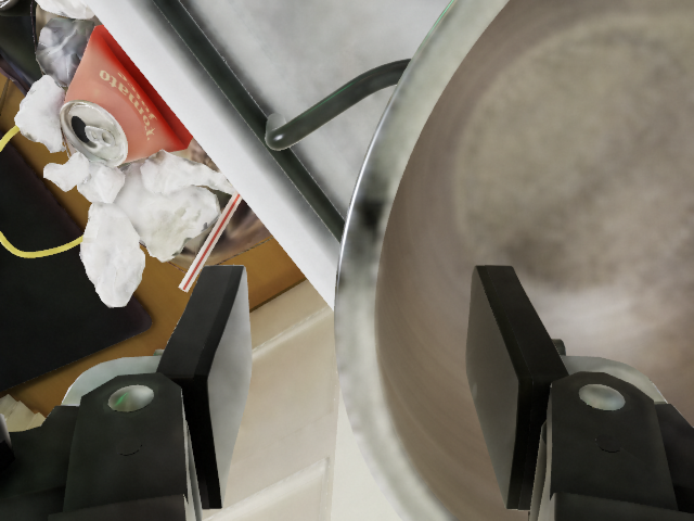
- Of the spot at x=286, y=447 and the stove grate at x=255, y=118, which lies nearer to the camera? Answer in JSON.
- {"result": "stove grate at x=255, y=118"}
- distance from camera to the spot at x=262, y=427? I need it in millimeters. Answer in JSON.
- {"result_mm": 1016}
- Roughly how far is the crumpled tissue at x=140, y=208 from the straw at x=189, y=276 in the actual scene? I need it in millimeters. Answer in JSON.
- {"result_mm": 63}
- depth of the spot at x=303, y=199
I need it in millimeters. Answer in JSON.
- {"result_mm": 264}
- Depth to the crumpled tissue at x=140, y=208, please. I need it in millimeters. Answer in JSON.
- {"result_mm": 529}
